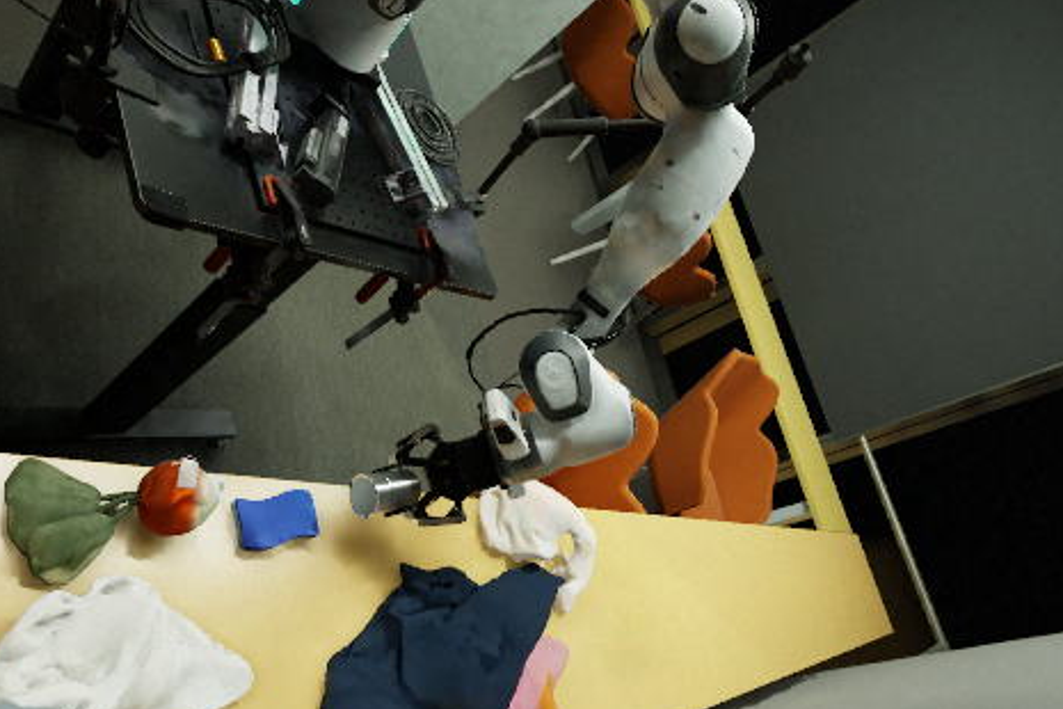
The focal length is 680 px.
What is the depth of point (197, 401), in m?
1.702
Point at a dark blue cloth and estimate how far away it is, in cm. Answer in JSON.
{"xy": [449, 655], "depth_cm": 93.5}
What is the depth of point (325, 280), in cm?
220.7
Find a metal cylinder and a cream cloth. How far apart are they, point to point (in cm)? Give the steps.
Metal cylinder: at (364, 492), depth ≈ 92.3 cm
Cream cloth: at (504, 522), depth ≈ 118.1 cm
Offset across the image ≈ 20.3 cm
Depth offset = 118.1 - 92.3 = 25.8 cm
Straight-line distance = sqrt(offset across the image^2 + depth offset^2) = sqrt(20.3^2 + 25.8^2) = 32.8 cm
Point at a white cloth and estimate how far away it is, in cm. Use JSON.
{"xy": [129, 664], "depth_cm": 62.5}
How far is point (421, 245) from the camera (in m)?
1.020
